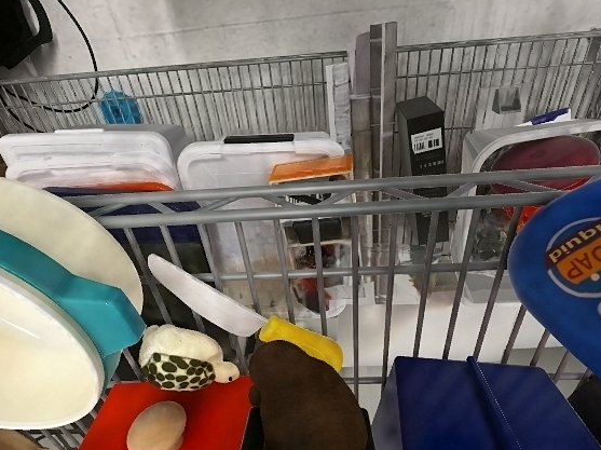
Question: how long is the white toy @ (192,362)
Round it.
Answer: It comes to about 6 centimetres.

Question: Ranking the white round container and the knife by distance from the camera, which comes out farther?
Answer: It would be the knife.

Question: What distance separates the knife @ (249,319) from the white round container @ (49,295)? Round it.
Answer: About 10 centimetres, straight-line.

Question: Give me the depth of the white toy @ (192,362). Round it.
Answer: It's roughly 21 centimetres from the lens.

